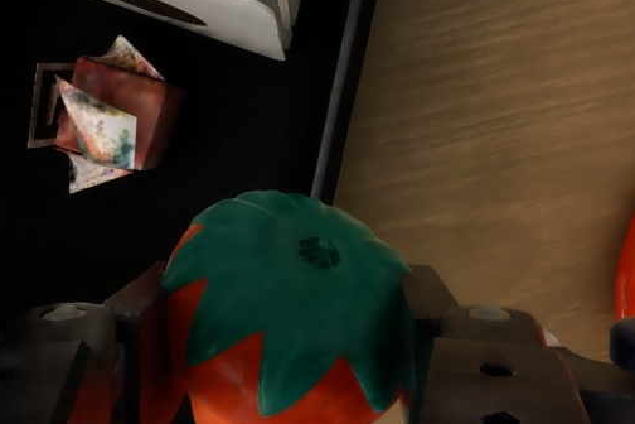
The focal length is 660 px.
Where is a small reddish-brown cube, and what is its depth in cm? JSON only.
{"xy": [101, 116], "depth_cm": 19.3}
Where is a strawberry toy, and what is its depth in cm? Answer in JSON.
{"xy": [316, 350], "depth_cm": 9.3}
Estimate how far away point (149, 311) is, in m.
0.09
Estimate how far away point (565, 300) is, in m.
0.25
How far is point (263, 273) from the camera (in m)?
0.10
